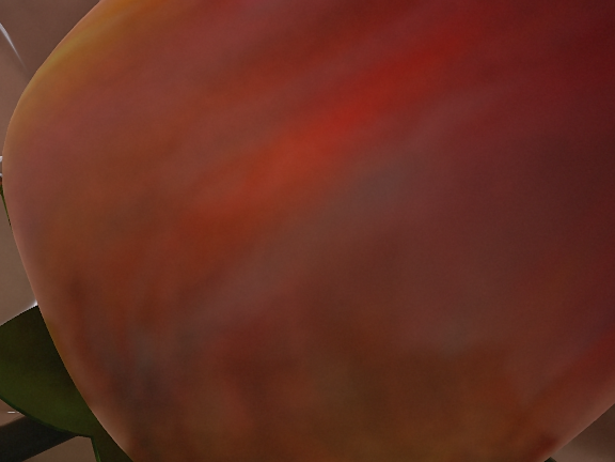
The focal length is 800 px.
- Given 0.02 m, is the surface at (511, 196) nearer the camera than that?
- No
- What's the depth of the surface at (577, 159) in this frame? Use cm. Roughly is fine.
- It's roughly 5 cm from the lens.
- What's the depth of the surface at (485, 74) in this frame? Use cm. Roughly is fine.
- Its depth is about 4 cm.
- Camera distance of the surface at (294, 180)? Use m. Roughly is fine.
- Around 0.04 m.
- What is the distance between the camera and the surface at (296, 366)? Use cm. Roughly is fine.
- Around 5 cm.
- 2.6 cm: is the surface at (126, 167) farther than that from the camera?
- Yes
